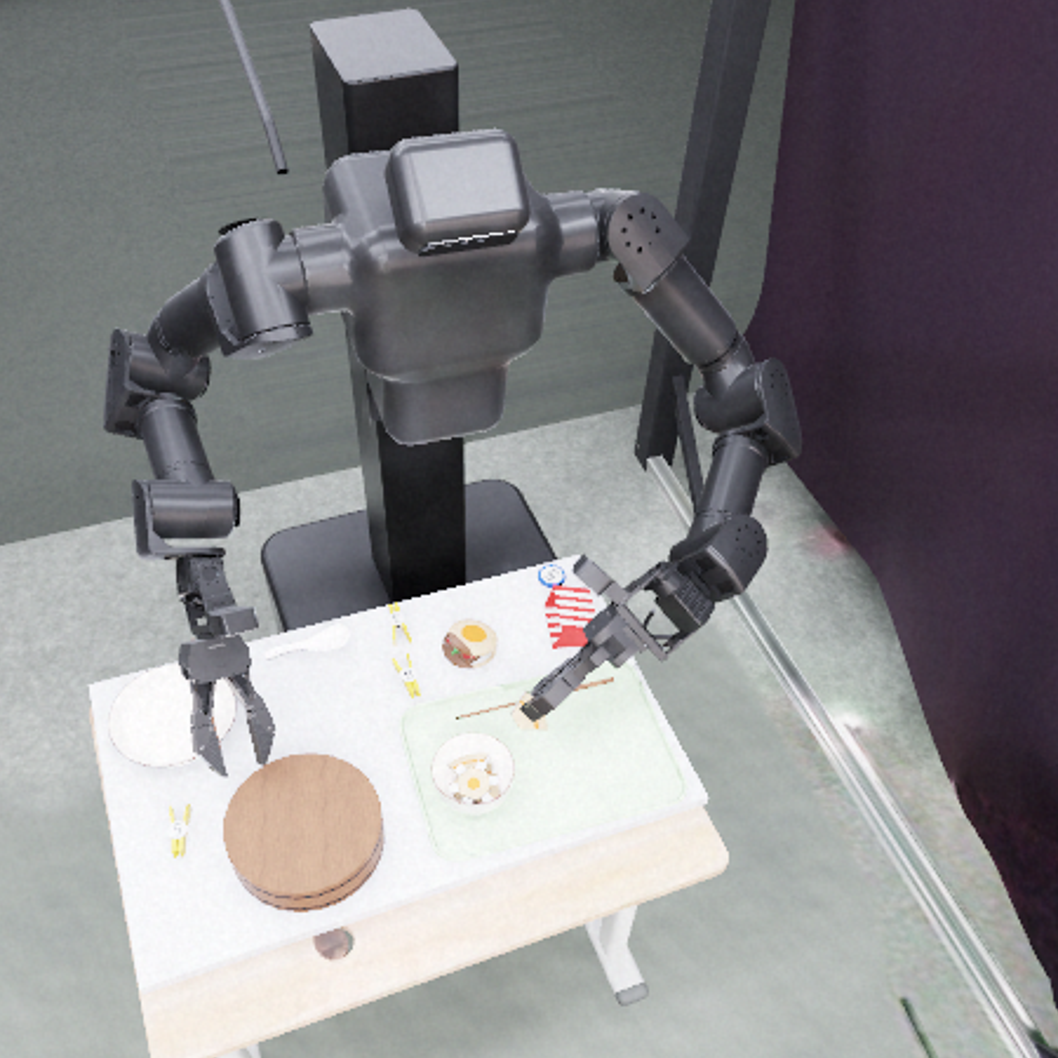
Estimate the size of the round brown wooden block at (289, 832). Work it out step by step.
True size ≈ 21.1 cm
Opposite edges: (223, 832), (384, 832)
Size in the image = 384 − 223 = 161 px
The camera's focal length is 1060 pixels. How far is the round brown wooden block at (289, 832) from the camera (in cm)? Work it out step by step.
Depth = focal length × true size / size in the image = 1060 × 21.1 / 161 = 138.9 cm
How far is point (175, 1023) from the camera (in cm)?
132.7
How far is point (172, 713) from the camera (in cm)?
157.1
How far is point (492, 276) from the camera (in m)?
1.303
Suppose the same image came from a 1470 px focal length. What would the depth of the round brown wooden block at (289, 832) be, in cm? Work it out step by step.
Depth = focal length × true size / size in the image = 1470 × 21.1 / 161 = 192.7 cm
